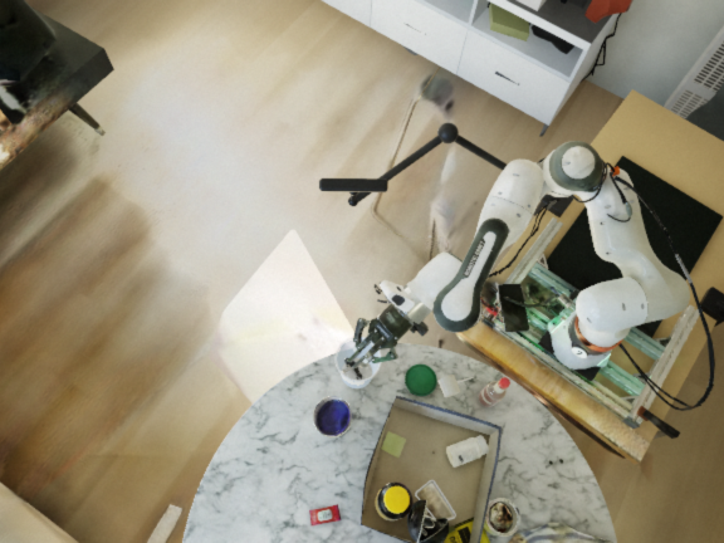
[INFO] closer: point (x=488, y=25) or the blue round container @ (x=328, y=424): the blue round container @ (x=328, y=424)
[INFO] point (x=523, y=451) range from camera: 1.45 meters
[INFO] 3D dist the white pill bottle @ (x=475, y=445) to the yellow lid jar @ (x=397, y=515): 0.27 meters
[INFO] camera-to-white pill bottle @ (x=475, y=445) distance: 1.40 meters
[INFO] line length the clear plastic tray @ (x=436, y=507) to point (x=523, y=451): 0.27 meters
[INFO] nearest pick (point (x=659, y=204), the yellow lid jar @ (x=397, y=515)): the yellow lid jar @ (x=397, y=515)
